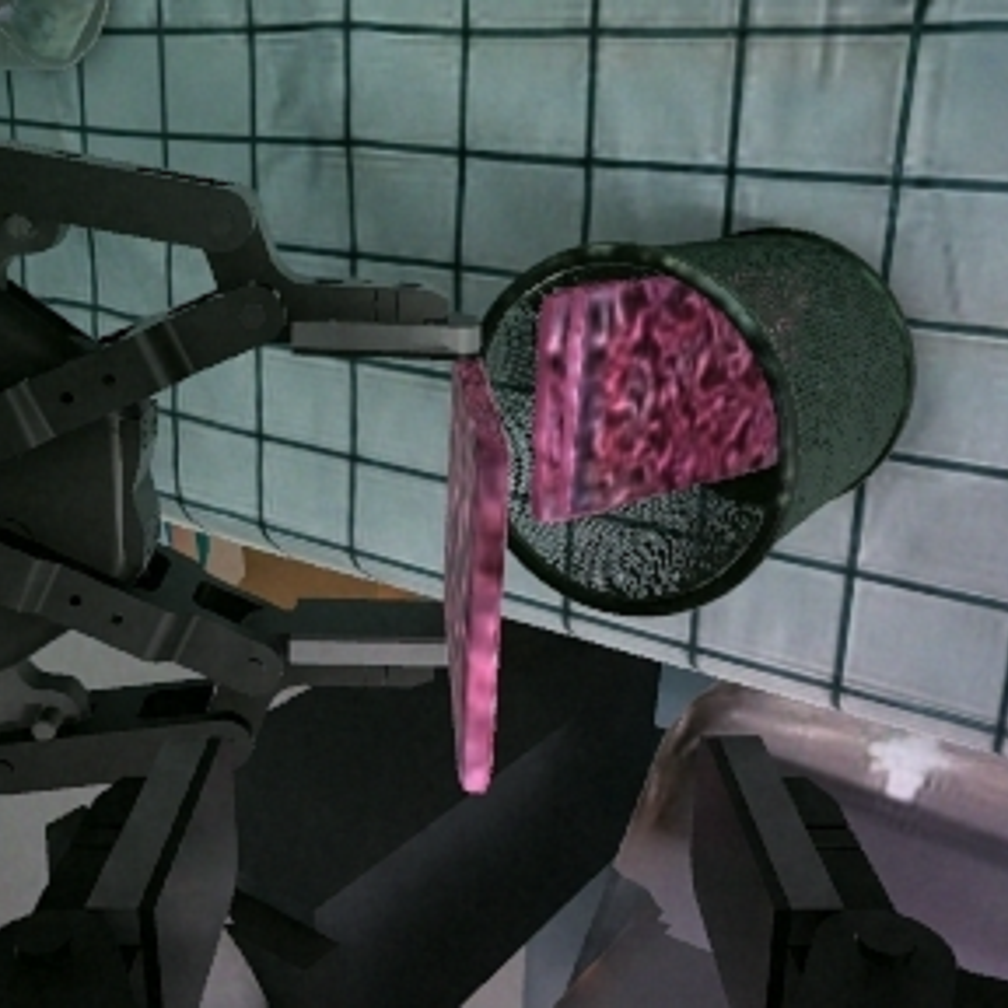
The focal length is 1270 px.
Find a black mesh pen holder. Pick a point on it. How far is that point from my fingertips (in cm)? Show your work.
Where the fingertips would meet: at (463, 812), depth ≈ 15.5 cm
Black mesh pen holder: at (824, 463), depth ≈ 30.0 cm
Forward = object depth − fingertip depth = 30.0 − 15.5 = 14.5 cm
Right of the fingertips ≈ 8.5 cm
Down from the fingertips ≈ -4.7 cm
Straight-line distance = √(forward² + right² + down²) = √(14.5² + 8.5² + (-4.7)²) = 17.5 cm
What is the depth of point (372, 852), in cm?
60.8
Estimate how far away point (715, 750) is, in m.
0.147
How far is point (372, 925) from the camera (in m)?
0.610
